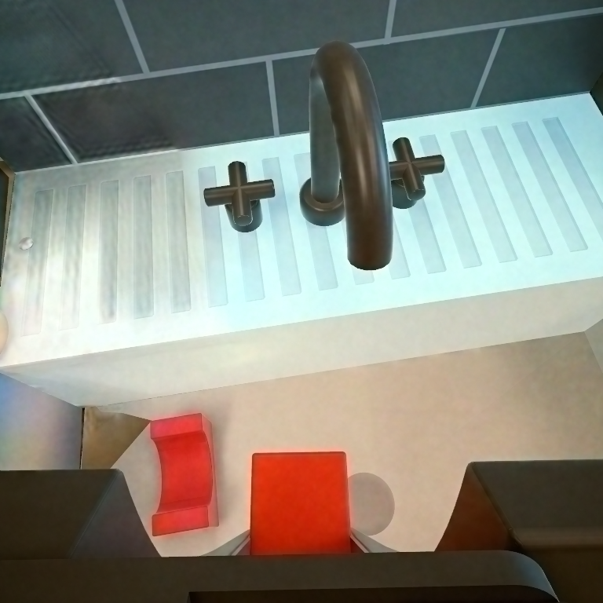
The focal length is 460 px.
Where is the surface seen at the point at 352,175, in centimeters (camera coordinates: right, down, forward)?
(1.4, -3.5, 12.7)

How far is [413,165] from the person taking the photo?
0.733 ft

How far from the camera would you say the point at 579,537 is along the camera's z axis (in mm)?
40

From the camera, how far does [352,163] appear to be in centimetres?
12.6

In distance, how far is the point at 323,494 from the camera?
136mm

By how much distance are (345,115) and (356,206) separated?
0.025 metres

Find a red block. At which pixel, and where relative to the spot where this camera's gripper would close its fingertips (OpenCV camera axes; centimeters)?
(195, 458), offset (-6.1, 1.6, 12.4)

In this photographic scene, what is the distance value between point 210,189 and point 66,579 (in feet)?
0.662

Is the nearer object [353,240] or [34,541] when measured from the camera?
[34,541]

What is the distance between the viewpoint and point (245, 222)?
0.719ft

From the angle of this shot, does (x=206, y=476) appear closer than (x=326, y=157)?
No

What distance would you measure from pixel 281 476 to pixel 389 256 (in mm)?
73

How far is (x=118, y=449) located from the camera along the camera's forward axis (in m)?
0.287

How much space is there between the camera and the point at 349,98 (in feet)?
0.416

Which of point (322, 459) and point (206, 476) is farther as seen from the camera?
point (206, 476)

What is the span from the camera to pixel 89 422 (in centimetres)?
29.5

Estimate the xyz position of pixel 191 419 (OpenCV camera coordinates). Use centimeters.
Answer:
(-6.3, 6.7, 26.4)
